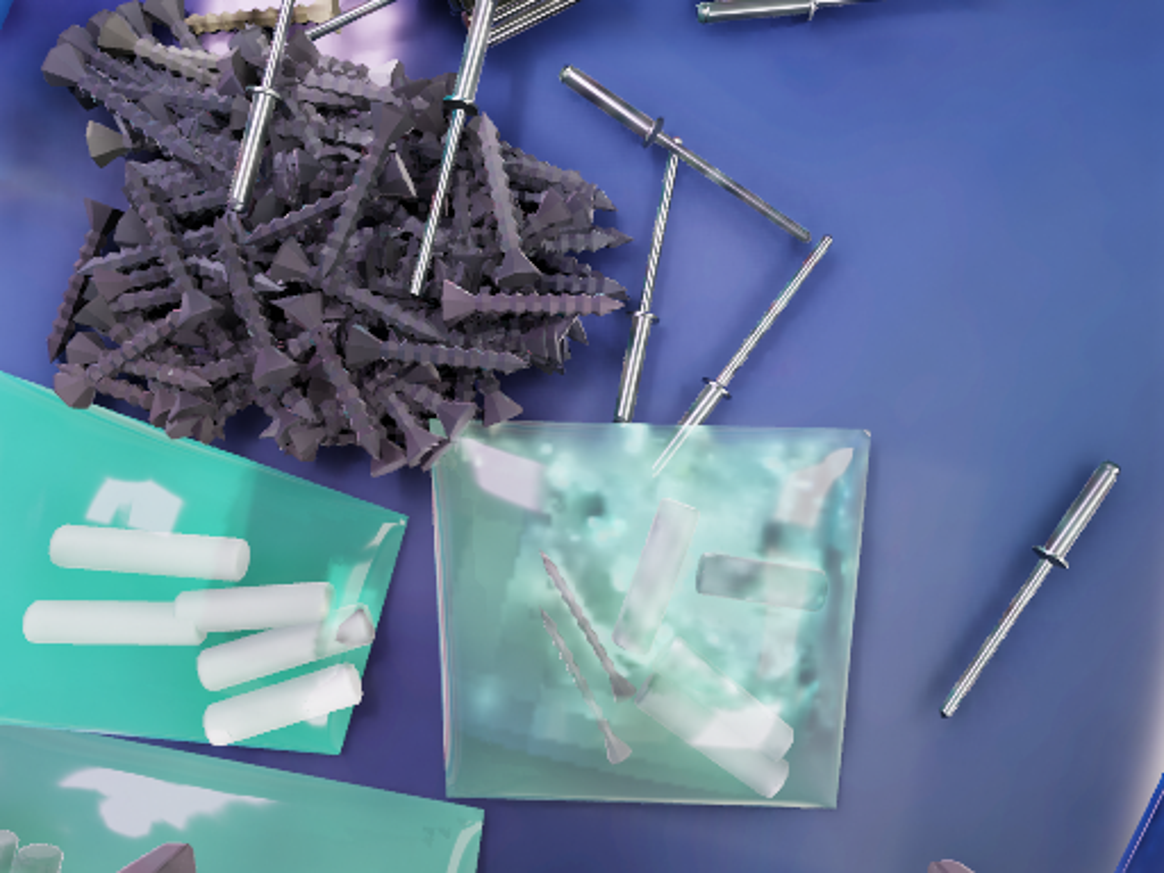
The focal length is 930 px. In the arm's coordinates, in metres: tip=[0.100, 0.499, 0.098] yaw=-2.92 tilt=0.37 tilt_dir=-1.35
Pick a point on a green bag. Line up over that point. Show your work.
Green bag: pixel (676, 605)
Spot straight below the gripper: (566, 783)
Offset right in the image ≈ 0.016 m
Offset up in the image ≈ 0.028 m
Image right, in the arm's axes = (cos(yaw), sin(yaw)) = (cos(-2.92), sin(-2.92)) = (-0.976, -0.220)
Image up, in the arm's axes = (-sin(yaw), cos(yaw)) = (0.220, -0.976)
Move = offset right × image right + offset up × image up = 0.016 × (-0.976, -0.220) + 0.028 × (0.220, -0.976) = (-0.009, -0.031) m
New position = tip + move = (0.100, 0.499) + (-0.009, -0.031) = (0.091, 0.468) m
Distance to move = √((-0.009)² + (-0.031)²) = 0.032 m
Lined up before moving (within 0.02 m)? 0.032 ≥ 0.02, so no
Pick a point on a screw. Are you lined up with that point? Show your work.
Screw: pixel (308, 310)
Spot straight below the gripper: (566, 783)
Offset right in the image ≈ -0.039 m
Offset up in the image ≈ 0.070 m
Image right, in the arm's axes = (cos(yaw), sin(yaw)) = (cos(-2.92), sin(-2.92)) = (-0.976, -0.220)
Image up, in the arm's axes = (-sin(yaw), cos(yaw)) = (0.220, -0.976)
Move = offset right × image right + offset up × image up = -0.039 × (-0.976, -0.220) + 0.070 × (0.220, -0.976) = (0.053, -0.060) m
New position = tip + move = (0.100, 0.499) + (0.053, -0.060) = (0.153, 0.439) m
Distance to move = √(0.053² + (-0.060)²) = 0.080 m
Lined up (within 0.02 m)? 0.080 ≥ 0.02, so no
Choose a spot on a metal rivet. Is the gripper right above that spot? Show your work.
Metal rivet: pixel (1056, 551)
Spot straight below the gripper: (566, 783)
Offset right in the image ≈ 0.076 m
Offset up in the image ≈ 0.036 m
Image right, in the arm's axes = (cos(yaw), sin(yaw)) = (cos(-2.92), sin(-2.92)) = (-0.976, -0.220)
Image up, in the arm's axes = (-sin(yaw), cos(yaw)) = (0.220, -0.976)
Move = offset right × image right + offset up × image up = 0.076 × (-0.976, -0.220) + 0.036 × (0.220, -0.976) = (-0.066, -0.052) m
New position = tip + move = (0.100, 0.499) + (-0.066, -0.052) = (0.034, 0.447) m
Distance to move = √((-0.066)² + (-0.052)²) = 0.084 m
Lined up (within 0.02 m)? 0.084 ≥ 0.02, so no
